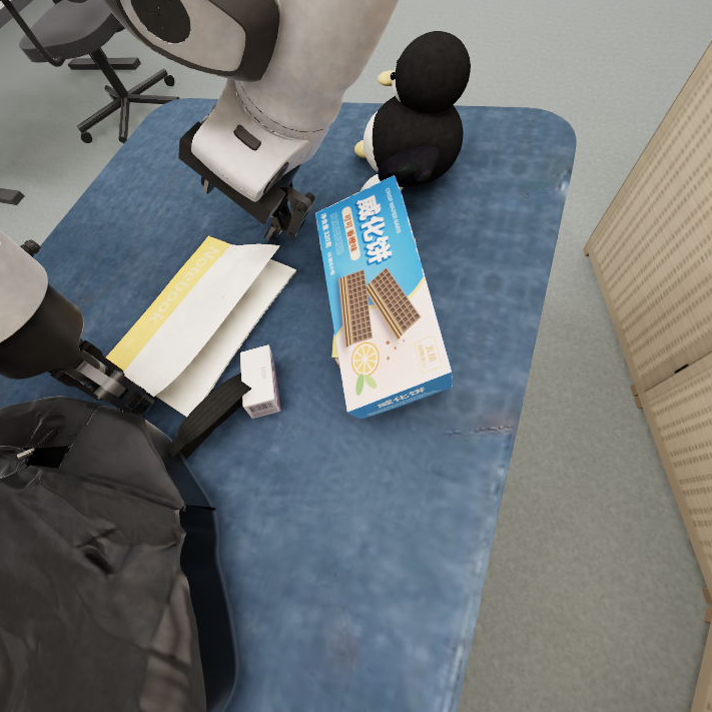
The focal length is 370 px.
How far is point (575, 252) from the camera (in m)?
1.238
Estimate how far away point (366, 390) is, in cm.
29.3
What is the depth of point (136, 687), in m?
0.242
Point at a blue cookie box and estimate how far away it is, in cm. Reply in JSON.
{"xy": [361, 232], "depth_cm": 35.2}
